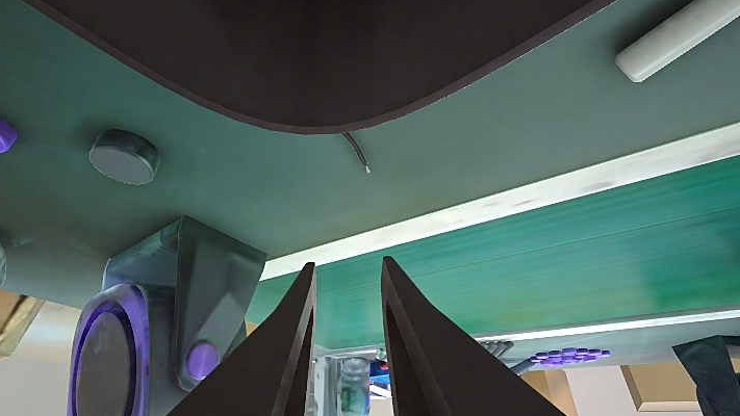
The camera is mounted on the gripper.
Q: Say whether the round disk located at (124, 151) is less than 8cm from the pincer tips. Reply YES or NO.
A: NO
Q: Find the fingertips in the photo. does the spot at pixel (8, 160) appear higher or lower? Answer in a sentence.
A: The spot at pixel (8, 160) is higher in the photo.
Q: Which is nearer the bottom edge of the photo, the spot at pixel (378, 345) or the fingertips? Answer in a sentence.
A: The spot at pixel (378, 345) is closer to the bottom edge than the fingertips.
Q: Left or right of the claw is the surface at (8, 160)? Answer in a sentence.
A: Compared with the jaws, the surface at (8, 160) is off to the left.
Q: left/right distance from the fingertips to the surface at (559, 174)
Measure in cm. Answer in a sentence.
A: The side offset from the fingertips to the surface at (559, 174) works out to 15.3cm to the right.
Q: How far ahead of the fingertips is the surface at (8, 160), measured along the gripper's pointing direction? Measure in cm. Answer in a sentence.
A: The forward offset of the surface at (8, 160) from the gripper's fingertips along the tool axis is 13.6cm.
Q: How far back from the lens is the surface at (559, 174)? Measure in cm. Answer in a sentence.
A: The surface at (559, 174) appears at a camera distance of 24.7cm.
